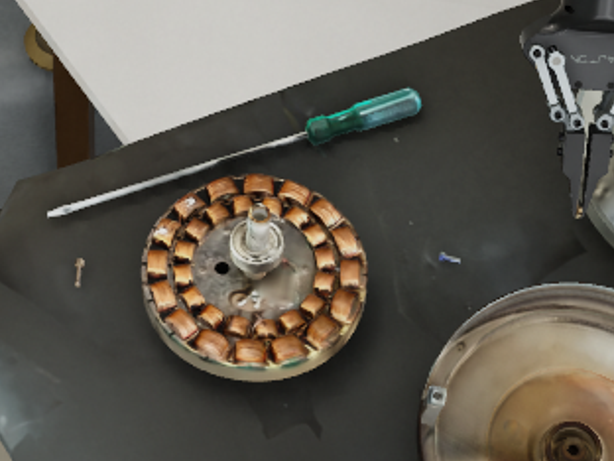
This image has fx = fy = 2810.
Input: Compute the depth of the large copper stator at (266, 310) in camera coordinates. Give it in m. Return JSON.
Output: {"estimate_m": 1.79}
Input: Compute the depth of the round metal cover at (585, 395) in camera coordinates. Give it in m. Return JSON.
Output: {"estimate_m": 1.80}
Input: Compute the depth of the long green screwdriver at (412, 103) in camera coordinates. Give it in m. Return JSON.
Output: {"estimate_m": 1.91}
Input: Compute the depth of the surface at (266, 56) in camera coordinates. Give it in m. Return JSON.
Output: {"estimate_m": 2.19}
Input: Compute the depth of the surface at (48, 371) in camera coordinates. Give it in m. Return JSON.
Output: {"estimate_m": 1.81}
Input: Compute the depth of the surface at (412, 125) in camera coordinates. Give it in m. Return JSON.
Output: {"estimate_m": 1.92}
